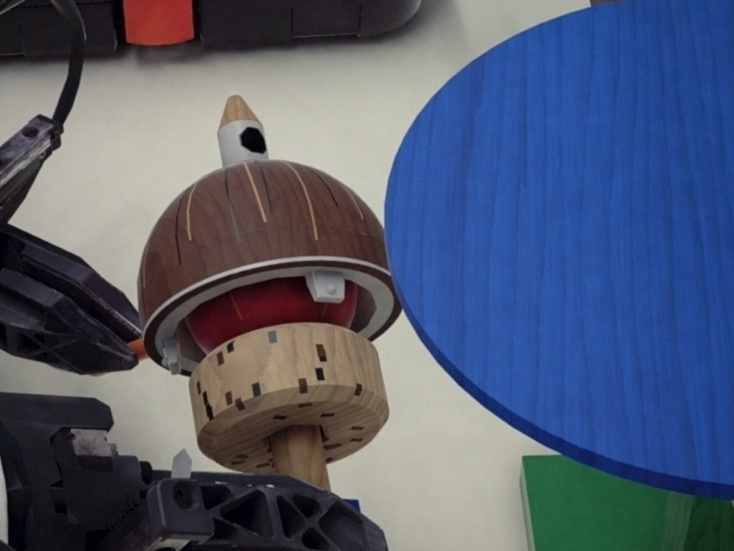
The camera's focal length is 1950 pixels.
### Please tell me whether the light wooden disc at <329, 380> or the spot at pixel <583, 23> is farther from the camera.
the light wooden disc at <329, 380>

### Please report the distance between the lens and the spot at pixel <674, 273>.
34.2 centimeters

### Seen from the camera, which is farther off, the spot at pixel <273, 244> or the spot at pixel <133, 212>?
the spot at pixel <133, 212>

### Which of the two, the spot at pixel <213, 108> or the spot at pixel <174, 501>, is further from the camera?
the spot at pixel <213, 108>

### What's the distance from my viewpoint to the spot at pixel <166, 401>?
74.6 centimeters

